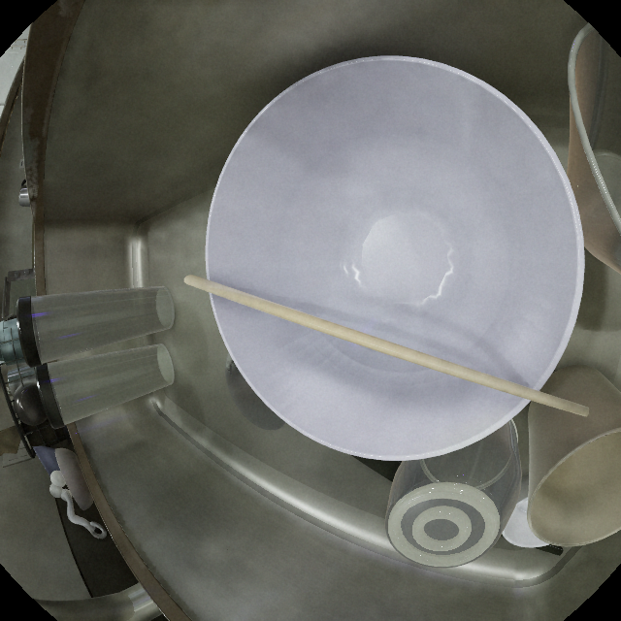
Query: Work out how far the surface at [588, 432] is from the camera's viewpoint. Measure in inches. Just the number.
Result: 2.4
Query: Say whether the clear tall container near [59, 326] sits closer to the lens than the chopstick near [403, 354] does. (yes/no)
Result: no
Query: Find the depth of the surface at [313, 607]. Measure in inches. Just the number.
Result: 5.8
